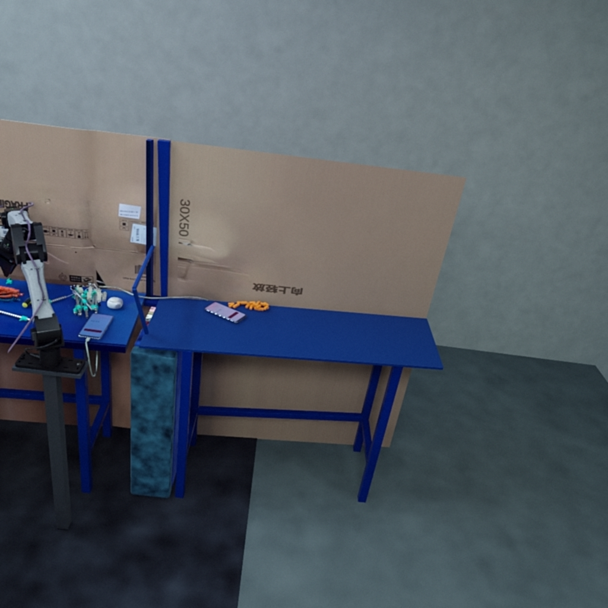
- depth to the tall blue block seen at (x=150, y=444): 2.3 m
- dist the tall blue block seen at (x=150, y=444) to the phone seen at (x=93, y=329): 0.5 m
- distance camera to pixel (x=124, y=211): 2.2 m
